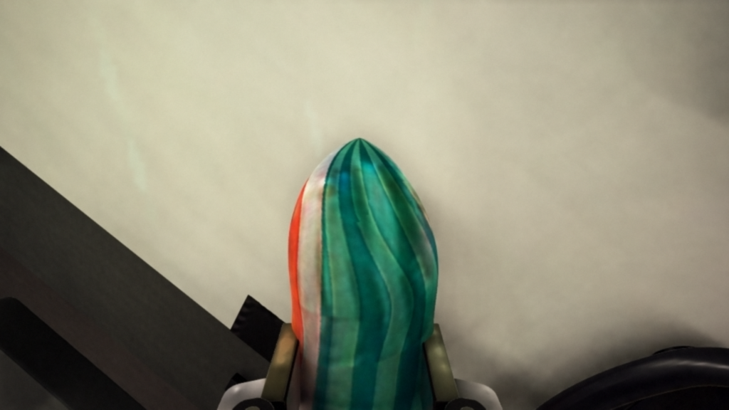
What distance is pixel (19, 74) from the camera at? Measure in centimetres.
Answer:
25.6
What's the camera depth reading for pixel (606, 161)? Measure in centimetres.
Answer:
16.1
Camera distance of pixel (426, 154)? Measure in centimetres.
Answer:
18.4
How far is pixel (699, 253) from me, looking through this camera? Measure in centimetres.
Answer:
16.0
Which of pixel (312, 316) and pixel (537, 57) is at the front, depth-wise?
Answer:
pixel (312, 316)
Would you say pixel (201, 221) lies more than 58 cm from where the camera is?
Answer:
no
Measure how far pixel (19, 74) and pixel (537, 57) are from each other. Measure in centimetres.
Answer:
28.9
